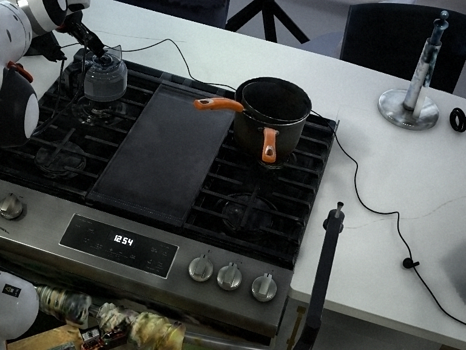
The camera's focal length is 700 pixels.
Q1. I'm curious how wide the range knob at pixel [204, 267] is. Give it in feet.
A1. I'd say 0.2ft.

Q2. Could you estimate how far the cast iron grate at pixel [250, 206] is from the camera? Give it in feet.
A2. Depth: 5.4ft.

